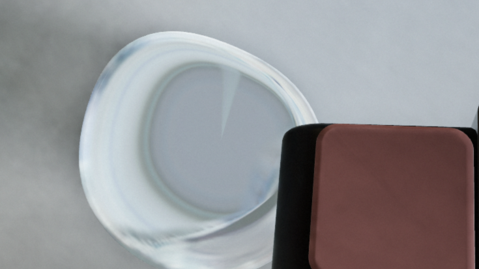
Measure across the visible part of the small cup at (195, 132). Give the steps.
Physical size: about 4.5 cm
Endpoints: (151, 265), (226, 43)
Size in pixels = sqrt((226 - 151)^2 + (265 - 43)^2) = 234 px
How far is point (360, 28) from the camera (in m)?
0.16
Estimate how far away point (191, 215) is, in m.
0.16
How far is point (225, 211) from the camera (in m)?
0.16
